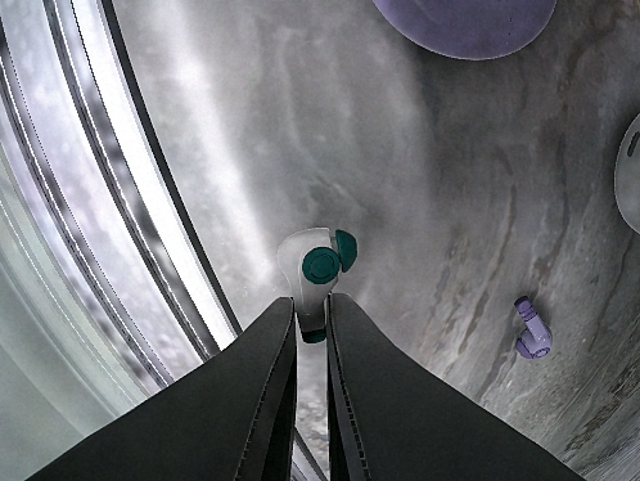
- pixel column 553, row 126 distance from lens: 91 mm
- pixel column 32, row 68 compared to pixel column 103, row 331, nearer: pixel column 32, row 68
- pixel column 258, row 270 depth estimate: 113 mm
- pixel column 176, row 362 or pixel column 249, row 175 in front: pixel column 249, row 175
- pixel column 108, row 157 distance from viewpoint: 98 mm
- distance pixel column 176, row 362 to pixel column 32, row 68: 122 mm
